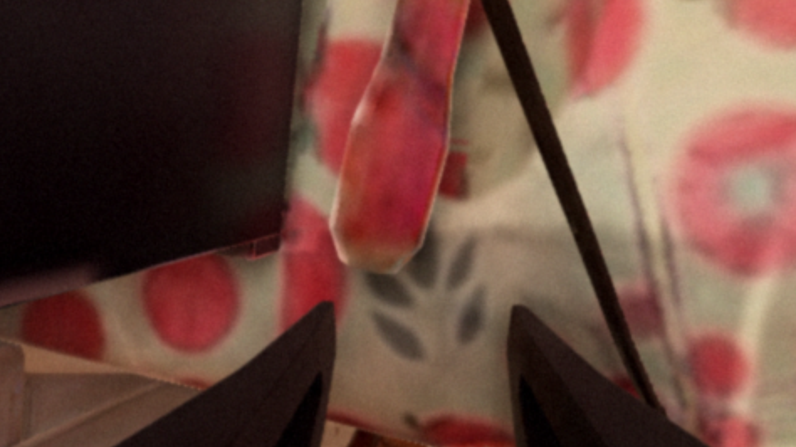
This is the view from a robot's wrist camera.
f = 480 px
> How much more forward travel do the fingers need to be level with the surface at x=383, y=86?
approximately 1.6 cm
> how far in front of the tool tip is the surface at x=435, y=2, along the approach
approximately 2.3 cm
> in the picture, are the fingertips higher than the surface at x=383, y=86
no
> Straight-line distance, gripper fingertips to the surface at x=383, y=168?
approximately 3.8 cm
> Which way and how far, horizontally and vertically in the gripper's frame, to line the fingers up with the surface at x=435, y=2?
right: 0.4 cm, then up: 6.8 cm
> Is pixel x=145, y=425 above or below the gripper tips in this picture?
below
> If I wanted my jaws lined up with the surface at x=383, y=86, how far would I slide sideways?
left: 0.8 cm
